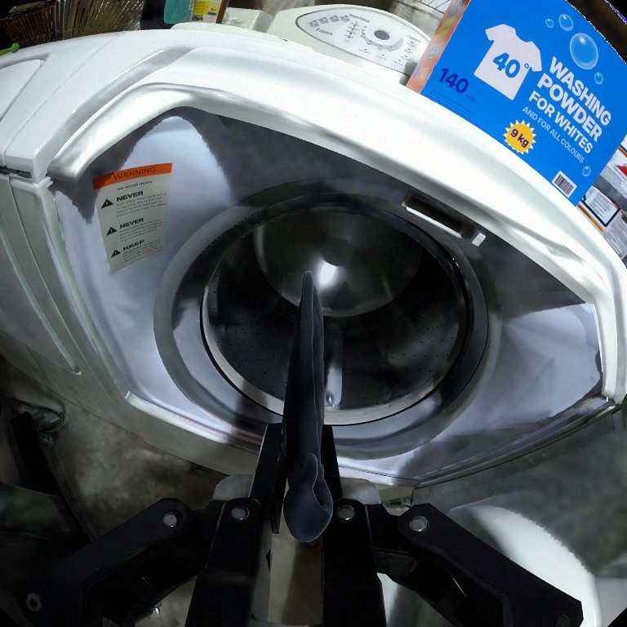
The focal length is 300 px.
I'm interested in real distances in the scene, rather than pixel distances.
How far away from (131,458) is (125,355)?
0.57m

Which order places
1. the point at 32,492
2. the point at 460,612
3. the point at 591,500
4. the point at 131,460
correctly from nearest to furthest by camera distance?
the point at 460,612 < the point at 591,500 < the point at 32,492 < the point at 131,460

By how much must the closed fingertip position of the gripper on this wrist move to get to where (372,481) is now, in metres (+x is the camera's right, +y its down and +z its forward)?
(0.117, 0.268, 0.383)

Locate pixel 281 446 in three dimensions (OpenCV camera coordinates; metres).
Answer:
(-0.011, 0.047, 0.097)

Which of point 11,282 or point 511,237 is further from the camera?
point 11,282

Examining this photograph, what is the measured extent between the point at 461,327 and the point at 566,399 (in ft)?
0.61

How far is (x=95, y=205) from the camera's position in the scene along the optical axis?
0.593 feet

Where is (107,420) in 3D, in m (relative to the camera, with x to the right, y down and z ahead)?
(-0.629, 0.328, 0.710)

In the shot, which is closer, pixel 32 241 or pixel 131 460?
pixel 32 241

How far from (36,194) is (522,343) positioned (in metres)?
0.50

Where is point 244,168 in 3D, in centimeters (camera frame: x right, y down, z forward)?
(-6.2, -12.9, 23.8)

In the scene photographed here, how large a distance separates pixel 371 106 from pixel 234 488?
23.9cm

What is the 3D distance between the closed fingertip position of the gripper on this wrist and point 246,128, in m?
0.23

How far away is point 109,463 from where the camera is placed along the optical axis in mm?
639

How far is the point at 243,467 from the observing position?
0.59 meters

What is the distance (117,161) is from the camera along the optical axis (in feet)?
0.56

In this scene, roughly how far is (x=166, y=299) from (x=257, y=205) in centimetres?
16.6

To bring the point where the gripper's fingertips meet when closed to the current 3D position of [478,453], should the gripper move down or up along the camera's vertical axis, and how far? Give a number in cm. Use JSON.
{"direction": "down", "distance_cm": 16.3}

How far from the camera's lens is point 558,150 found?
9.90 inches

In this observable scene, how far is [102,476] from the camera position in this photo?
1.988ft

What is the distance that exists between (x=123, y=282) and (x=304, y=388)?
259mm

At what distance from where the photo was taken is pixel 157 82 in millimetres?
159

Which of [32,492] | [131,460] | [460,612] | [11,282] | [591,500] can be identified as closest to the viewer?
[460,612]

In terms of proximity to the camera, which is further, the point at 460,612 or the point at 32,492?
the point at 32,492

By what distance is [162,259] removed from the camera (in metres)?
0.29

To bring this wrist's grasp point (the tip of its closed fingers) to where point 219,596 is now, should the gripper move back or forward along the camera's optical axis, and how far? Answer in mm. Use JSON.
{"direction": "back", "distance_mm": 73}

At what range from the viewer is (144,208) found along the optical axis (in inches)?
8.59
